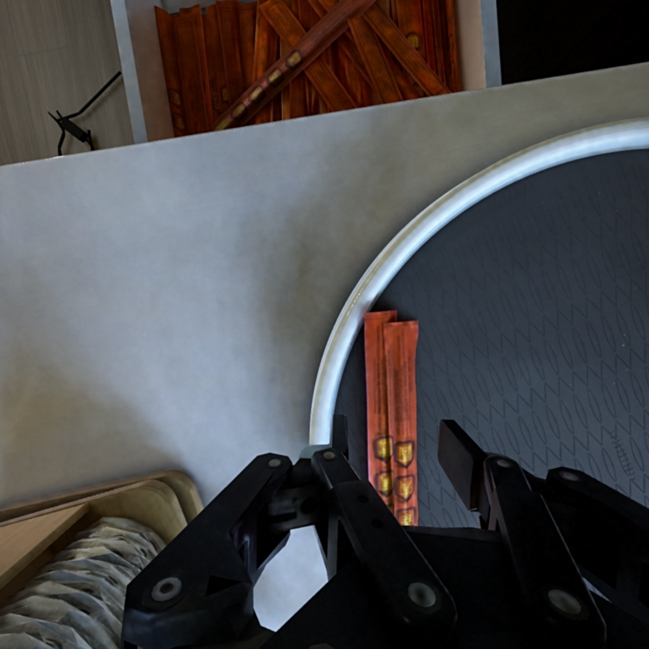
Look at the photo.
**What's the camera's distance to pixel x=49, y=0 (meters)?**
Around 1.049m.

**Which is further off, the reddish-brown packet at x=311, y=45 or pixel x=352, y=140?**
The reddish-brown packet at x=311, y=45.

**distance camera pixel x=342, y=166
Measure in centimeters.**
Around 24.2cm.

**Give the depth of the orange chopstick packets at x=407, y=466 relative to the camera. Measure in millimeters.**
Around 235mm.

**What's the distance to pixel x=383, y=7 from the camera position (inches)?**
Around 13.9in.

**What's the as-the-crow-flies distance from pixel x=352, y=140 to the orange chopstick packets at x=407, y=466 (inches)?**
Around 9.6in.

